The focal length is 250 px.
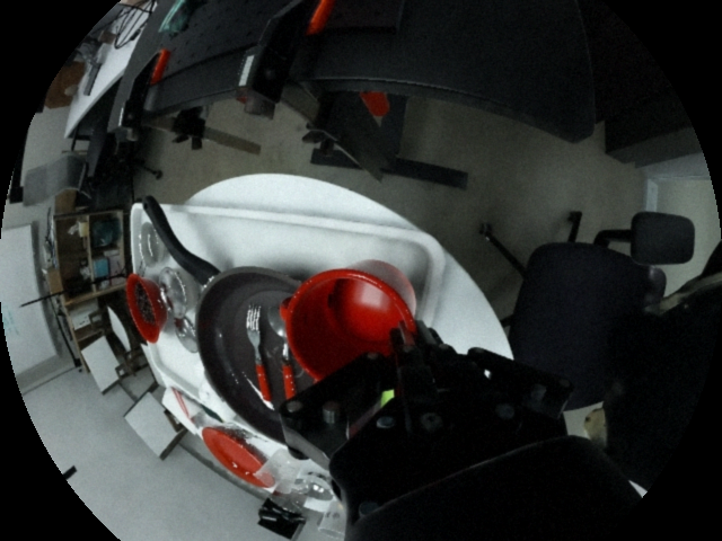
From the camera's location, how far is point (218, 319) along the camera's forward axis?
0.364 meters

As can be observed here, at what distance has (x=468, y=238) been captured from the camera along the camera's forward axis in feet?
3.061

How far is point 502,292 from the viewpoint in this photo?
93.6 centimetres

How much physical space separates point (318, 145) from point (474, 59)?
40.98 inches

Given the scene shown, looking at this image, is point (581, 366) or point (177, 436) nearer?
point (581, 366)

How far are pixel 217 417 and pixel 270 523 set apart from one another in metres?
1.068

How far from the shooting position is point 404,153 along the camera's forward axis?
0.928 meters

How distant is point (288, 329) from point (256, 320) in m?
0.206

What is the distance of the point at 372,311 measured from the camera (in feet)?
0.756

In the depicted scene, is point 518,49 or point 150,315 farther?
point 150,315

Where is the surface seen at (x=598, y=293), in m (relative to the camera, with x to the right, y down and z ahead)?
(0.610, 0.059, 0.433)

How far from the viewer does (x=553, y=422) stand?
59 millimetres

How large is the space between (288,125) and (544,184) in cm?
118.0

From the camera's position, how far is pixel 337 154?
2.926 feet

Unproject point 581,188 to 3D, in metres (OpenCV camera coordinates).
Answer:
(0.954, -0.354, 0.739)

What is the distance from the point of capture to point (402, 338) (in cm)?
14.2

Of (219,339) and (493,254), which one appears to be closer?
(219,339)

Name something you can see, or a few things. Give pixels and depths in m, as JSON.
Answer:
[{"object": "clear plastic container", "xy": [284, 464], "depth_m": 0.389}, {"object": "round silver cookware", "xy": [166, 282], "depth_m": 0.366}, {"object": "red plate", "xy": [218, 441], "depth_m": 0.530}]
